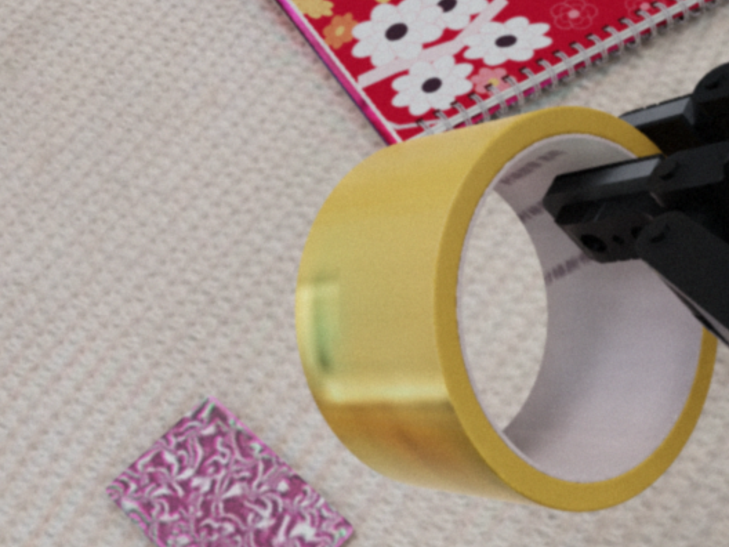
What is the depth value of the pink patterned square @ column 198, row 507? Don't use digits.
Four hundred fifty-seven millimetres
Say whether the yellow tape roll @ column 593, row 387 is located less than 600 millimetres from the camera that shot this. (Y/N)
Y
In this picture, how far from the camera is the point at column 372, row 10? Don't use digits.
Five hundred seventy-four millimetres
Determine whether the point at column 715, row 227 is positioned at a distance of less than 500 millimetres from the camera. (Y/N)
Y
